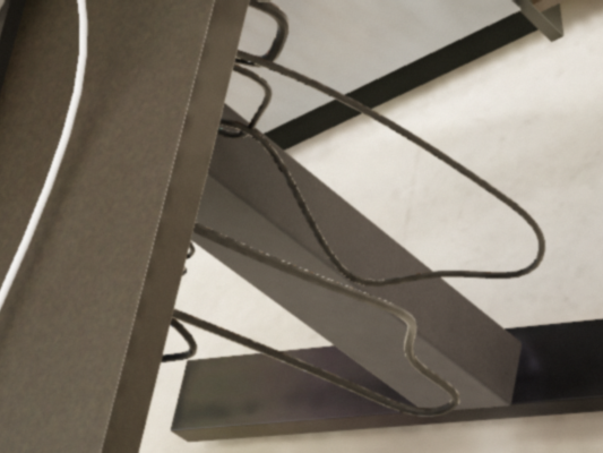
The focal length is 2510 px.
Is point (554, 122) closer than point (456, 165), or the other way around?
point (456, 165)

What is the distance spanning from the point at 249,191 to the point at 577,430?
380 mm

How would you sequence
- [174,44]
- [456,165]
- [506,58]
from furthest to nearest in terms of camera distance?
[506,58], [456,165], [174,44]

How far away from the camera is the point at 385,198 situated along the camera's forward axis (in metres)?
2.149

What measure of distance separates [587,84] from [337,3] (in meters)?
0.217

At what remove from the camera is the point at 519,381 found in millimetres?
1915

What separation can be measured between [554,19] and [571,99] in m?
0.078

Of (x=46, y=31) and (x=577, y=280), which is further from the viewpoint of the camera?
(x=577, y=280)

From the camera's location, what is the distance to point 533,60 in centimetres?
212.0

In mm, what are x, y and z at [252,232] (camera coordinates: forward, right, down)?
(1717, -33, 4)

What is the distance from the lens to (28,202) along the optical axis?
1275 mm

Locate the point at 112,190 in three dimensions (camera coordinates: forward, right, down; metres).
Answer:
(1.241, -0.093, -0.018)

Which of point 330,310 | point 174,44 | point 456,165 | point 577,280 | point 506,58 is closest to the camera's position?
point 174,44

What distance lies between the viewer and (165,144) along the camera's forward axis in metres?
1.233

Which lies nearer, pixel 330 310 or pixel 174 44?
pixel 174 44

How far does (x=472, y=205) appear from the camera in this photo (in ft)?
6.837

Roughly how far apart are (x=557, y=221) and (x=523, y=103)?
13.2 centimetres

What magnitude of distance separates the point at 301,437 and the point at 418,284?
0.296 meters

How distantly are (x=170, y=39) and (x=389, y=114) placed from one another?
0.935 metres

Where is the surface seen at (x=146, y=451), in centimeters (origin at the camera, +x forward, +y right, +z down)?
(217.8, -13.5, 19.5)

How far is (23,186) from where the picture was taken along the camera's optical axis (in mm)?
1284

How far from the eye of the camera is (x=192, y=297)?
2.235 meters

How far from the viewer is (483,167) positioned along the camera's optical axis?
6.879 feet
